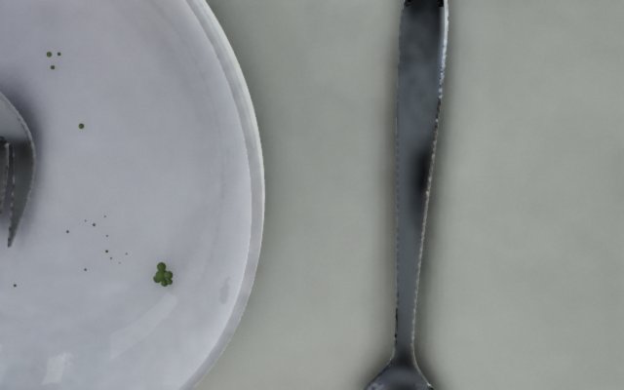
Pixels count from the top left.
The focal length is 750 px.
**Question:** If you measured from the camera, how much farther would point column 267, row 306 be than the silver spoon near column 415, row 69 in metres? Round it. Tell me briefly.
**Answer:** Point column 267, row 306 sits 0.04 m further back.

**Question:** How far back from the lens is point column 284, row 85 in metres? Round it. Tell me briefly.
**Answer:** It's about 0.24 m away.

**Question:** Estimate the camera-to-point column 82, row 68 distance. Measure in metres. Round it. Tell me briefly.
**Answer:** Around 0.24 m.

